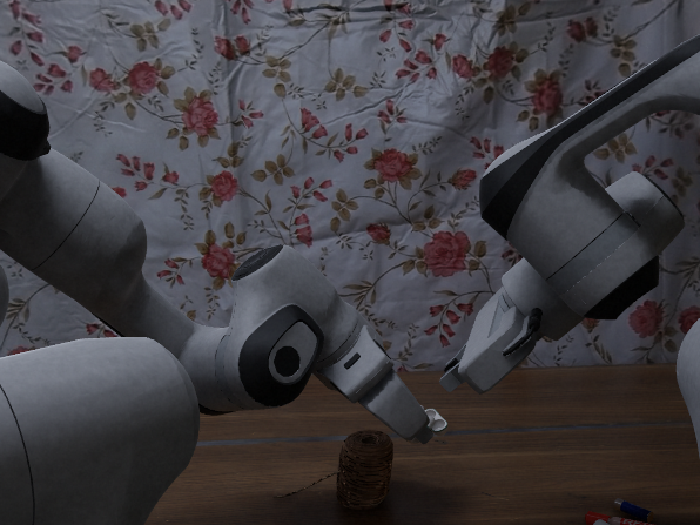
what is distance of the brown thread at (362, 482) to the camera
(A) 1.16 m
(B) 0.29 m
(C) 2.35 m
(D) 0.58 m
A
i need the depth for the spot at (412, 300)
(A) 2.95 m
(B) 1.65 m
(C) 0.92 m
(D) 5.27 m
B
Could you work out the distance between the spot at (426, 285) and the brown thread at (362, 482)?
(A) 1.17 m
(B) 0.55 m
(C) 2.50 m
B
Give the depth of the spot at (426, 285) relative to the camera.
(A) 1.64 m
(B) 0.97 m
A
